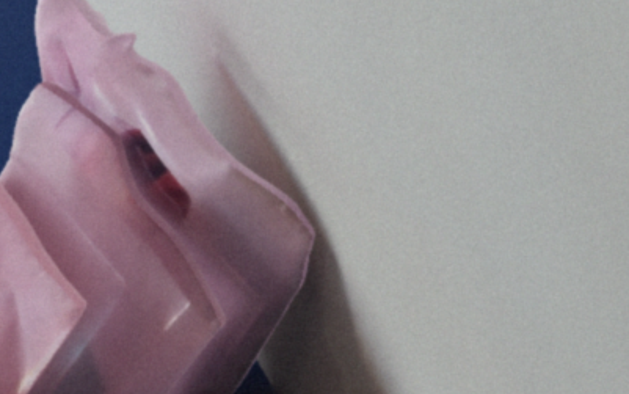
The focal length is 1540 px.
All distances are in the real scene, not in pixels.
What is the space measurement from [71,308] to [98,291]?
0.059m

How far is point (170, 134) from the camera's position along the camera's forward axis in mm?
786

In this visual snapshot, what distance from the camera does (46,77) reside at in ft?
2.923

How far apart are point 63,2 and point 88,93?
0.050 metres

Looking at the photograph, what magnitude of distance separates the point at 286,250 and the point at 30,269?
129 mm

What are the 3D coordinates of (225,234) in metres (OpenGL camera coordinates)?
(-0.047, -0.020, -0.805)

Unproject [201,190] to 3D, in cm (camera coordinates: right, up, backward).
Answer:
(-5.8, 0.3, -79.0)

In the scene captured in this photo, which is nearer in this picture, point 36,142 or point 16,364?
point 16,364

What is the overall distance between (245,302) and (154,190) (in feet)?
0.260

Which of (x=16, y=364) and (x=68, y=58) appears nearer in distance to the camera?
(x=16, y=364)

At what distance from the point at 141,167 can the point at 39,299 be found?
0.112 m

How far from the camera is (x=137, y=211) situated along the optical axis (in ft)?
2.655

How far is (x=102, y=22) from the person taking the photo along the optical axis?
0.847 m

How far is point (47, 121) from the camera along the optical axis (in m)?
0.830

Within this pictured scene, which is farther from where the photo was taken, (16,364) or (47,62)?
(47,62)

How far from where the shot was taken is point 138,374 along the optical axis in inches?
31.49

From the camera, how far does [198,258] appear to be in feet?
2.742

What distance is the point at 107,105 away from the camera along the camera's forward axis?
821mm

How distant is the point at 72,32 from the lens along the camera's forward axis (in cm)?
81.4

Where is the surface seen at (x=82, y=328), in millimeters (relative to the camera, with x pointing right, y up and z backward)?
(-125, -71, -823)

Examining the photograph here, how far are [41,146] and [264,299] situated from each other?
0.147 m
